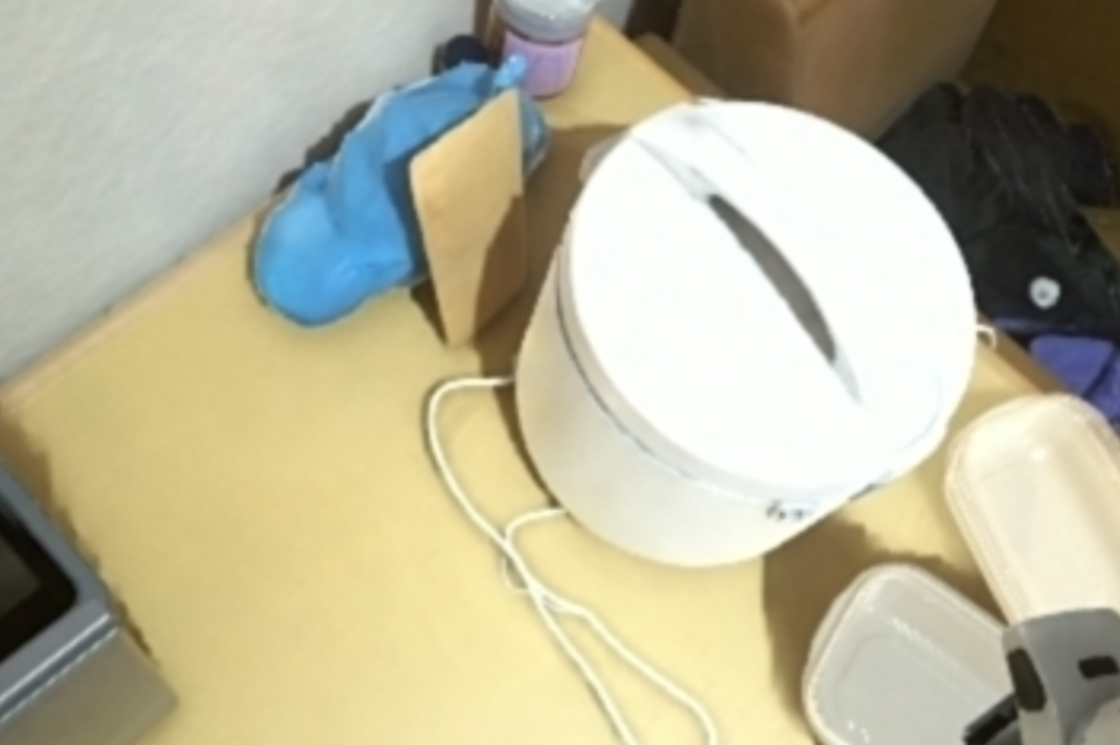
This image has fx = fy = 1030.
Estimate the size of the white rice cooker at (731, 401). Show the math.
True size ≈ 31.1 cm
Endpoints: (678, 562), (825, 121)
Size in the image = sqrt((825 - 678)^2 + (562 - 121)^2) = 465 px
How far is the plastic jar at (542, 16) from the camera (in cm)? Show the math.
True size ≈ 8.1 cm
Endpoints: (493, 0), (588, 31)
Size in the image = sqrt((588 - 493)^2 + (31 - 0)^2) = 100 px
Depth = focal length * true size / size in the image = 1030 * 8.1 / 100 = 83.4 cm
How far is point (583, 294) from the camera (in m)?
0.58
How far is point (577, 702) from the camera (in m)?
0.72
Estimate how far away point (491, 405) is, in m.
0.80
